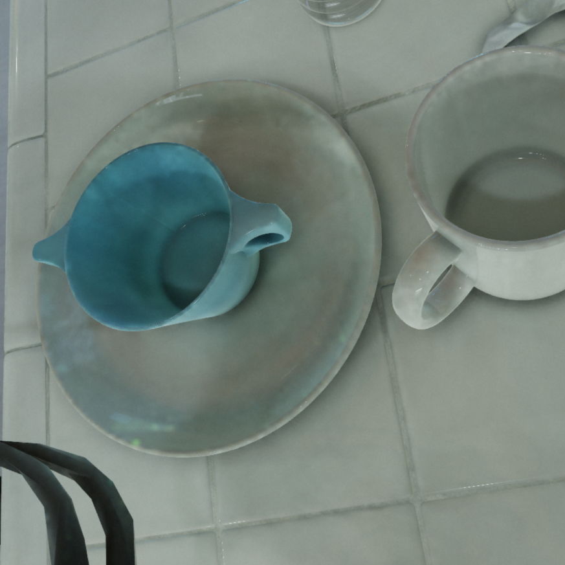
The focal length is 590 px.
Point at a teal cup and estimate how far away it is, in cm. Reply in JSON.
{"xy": [186, 250], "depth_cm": 35.9}
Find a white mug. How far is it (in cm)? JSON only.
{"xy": [518, 176], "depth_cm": 31.1}
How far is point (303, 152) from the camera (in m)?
0.351
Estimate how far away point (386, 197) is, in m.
0.340
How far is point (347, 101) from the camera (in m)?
0.365
